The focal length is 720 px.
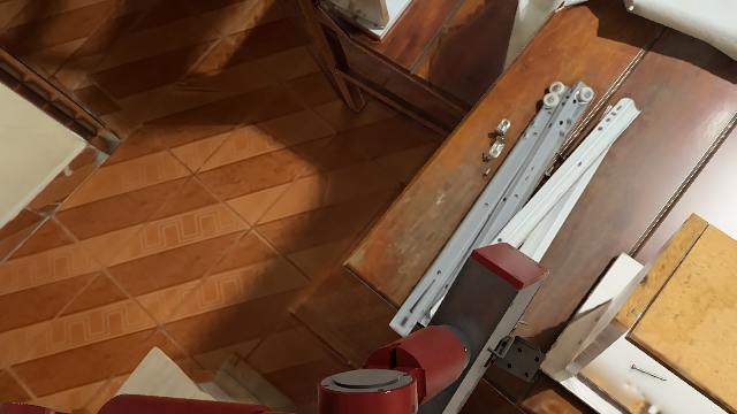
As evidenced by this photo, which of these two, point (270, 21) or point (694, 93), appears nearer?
point (694, 93)

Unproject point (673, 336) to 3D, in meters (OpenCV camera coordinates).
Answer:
(0.193, 0.082, 0.458)

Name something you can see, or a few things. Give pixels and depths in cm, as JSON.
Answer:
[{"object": "grey drawer slide", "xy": [412, 306], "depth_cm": 82.8}, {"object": "grey drawer slides", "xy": [549, 152], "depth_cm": 85.5}, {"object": "white drawer slide", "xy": [603, 132], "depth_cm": 83.8}]

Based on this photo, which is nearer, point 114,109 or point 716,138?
point 716,138

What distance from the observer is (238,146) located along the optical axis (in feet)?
5.827

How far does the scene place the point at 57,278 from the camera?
174.5 cm

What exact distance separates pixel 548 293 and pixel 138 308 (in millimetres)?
1162

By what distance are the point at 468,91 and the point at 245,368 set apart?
32.54 inches

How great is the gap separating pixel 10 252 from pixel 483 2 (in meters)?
1.275

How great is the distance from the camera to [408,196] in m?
0.872

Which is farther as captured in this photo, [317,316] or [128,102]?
[128,102]

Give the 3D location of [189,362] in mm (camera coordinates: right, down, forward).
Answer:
(-411, 358, 1656)

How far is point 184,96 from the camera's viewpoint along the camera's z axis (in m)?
1.828

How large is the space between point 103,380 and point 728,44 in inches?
57.17

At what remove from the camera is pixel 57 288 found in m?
1.739

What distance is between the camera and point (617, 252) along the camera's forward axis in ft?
2.711

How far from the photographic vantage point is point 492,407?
1.555 m

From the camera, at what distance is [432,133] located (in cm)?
172.6
